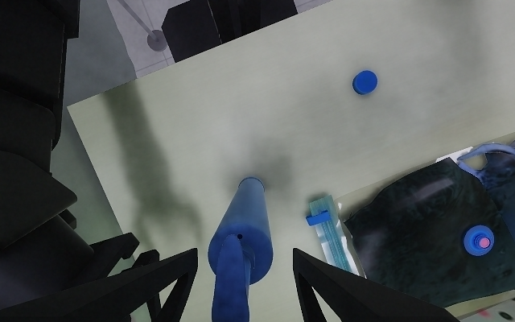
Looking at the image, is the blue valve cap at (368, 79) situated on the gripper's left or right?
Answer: Right.
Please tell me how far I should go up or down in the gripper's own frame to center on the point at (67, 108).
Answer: Up: 14.5 centimetres.
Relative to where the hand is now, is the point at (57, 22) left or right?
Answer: Left.
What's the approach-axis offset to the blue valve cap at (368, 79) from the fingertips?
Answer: 16.8 centimetres.
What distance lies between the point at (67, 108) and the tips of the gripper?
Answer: 40.3 centimetres.
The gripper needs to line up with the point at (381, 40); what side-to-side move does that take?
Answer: Right: 21.3 centimetres.
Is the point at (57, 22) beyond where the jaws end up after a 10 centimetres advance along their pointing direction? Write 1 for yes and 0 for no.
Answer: 0
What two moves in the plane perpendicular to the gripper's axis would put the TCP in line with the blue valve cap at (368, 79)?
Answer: Right: 18.7 centimetres / up: 18.6 centimetres.
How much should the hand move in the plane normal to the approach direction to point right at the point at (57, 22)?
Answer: Left: 19.8 centimetres / up: 20.2 centimetres.
